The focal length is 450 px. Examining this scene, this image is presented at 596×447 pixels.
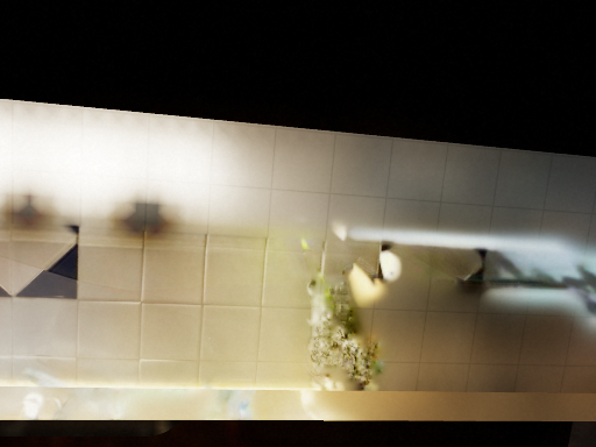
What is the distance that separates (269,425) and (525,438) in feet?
3.15

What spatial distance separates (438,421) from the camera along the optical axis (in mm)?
1594

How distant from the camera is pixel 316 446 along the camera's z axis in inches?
60.79

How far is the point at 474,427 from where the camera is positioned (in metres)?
1.62

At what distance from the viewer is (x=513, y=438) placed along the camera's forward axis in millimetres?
1648

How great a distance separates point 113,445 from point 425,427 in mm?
1064

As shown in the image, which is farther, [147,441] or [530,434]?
[530,434]

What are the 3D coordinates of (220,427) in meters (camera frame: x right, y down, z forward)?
(-0.258, 0.682, 1.487)

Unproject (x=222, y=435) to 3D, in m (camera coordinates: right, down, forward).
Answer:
(-0.252, 0.712, 1.492)

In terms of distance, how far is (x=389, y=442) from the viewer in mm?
1581

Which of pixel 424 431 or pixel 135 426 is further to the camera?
pixel 424 431

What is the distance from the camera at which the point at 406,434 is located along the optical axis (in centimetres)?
158.5

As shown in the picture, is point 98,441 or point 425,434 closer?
point 98,441

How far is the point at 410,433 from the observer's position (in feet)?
5.20

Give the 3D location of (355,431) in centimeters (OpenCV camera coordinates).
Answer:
(20.1, 72.6, 155.6)

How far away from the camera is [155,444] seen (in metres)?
1.47

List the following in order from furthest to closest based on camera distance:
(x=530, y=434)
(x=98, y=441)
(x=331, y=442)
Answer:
(x=530, y=434) > (x=331, y=442) > (x=98, y=441)

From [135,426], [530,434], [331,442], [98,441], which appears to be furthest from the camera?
[530,434]

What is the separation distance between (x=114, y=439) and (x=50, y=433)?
0.51m

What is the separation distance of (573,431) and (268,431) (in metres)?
1.14

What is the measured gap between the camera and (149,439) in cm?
146.0

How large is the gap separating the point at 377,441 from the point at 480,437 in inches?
15.26

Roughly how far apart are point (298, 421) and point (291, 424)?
2.5 centimetres
